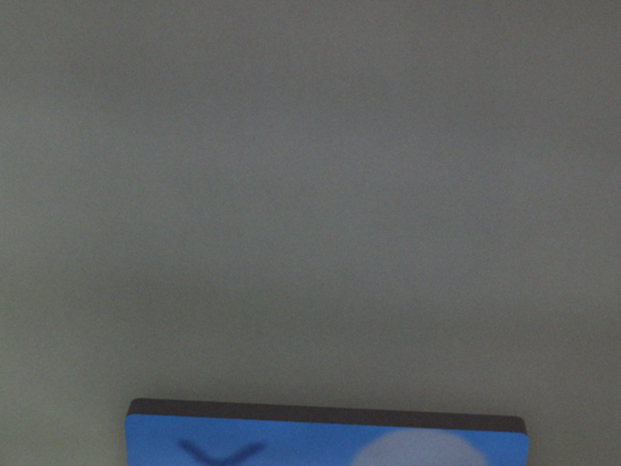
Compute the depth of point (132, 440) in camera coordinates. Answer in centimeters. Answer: 9.9cm
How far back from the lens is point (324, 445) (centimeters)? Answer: 9.8cm
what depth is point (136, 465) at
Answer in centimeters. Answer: 10.0cm
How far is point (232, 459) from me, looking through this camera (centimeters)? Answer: 10.0cm
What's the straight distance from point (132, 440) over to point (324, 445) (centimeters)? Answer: 1.9cm
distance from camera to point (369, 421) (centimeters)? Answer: 9.7cm
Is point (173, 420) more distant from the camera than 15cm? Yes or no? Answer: no
